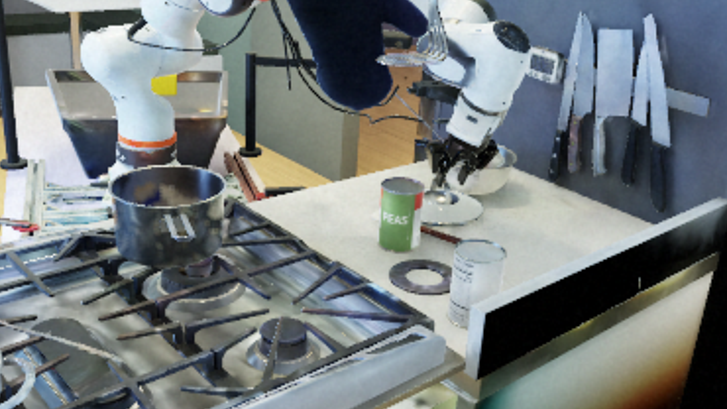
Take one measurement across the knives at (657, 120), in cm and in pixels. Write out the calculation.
Actual size ≈ 35.8 cm
Endpoints: (654, 23), (661, 212)
Apparent size = √((661 − 654)² + (212 − 23)²) = 189 px
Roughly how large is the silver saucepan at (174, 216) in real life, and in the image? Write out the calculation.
Actual size ≈ 15.4 cm
Endpoints: (113, 216), (223, 216)
Apparent size = 223 − 113 = 110 px
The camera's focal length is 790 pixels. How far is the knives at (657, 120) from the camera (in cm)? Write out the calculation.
Distance = focal length × actual size / apparent size = 790 × 35.8 / 189 = 149.6 cm
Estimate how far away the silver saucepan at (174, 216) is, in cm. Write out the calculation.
Distance = focal length × actual size / apparent size = 790 × 15.4 / 110 = 110.6 cm
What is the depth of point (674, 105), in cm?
147.0
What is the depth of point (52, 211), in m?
1.667
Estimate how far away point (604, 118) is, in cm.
158.3
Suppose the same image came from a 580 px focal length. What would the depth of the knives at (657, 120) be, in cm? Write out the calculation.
Distance = focal length × actual size / apparent size = 580 × 35.8 / 189 = 109.9 cm
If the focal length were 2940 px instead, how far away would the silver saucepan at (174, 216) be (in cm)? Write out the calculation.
Distance = focal length × actual size / apparent size = 2940 × 15.4 / 110 = 411.6 cm
